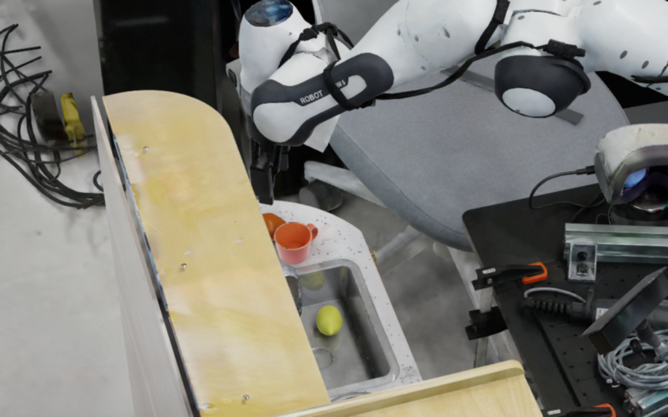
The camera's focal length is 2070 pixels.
Would the yellow lemon make it through a 0.072 m-wide passage? Yes or no?
yes

Would the orange cup seen at 285,236 make it through a 0.03 m-wide passage? Yes or no?
no

